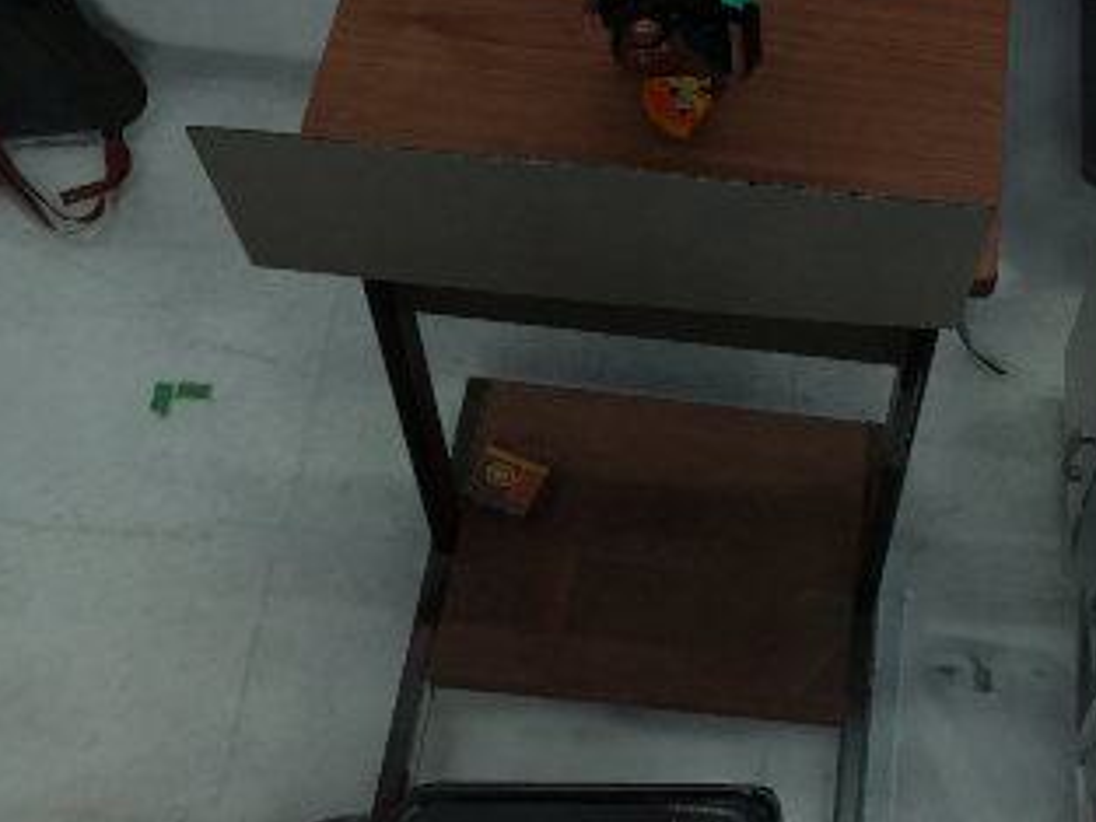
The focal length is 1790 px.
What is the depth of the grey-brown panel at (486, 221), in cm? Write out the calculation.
Real size: about 59.7 cm
Edge pixels: (217, 195), (976, 271)
Size in pixels = sqrt((976 - 217)^2 + (271 - 195)^2) = 763 px
Distance = focal length * real size / size in pixels = 1790 * 59.7 / 763 = 140.1 cm
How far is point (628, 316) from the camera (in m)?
1.669
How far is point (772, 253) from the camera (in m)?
1.402
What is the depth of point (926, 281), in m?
1.428
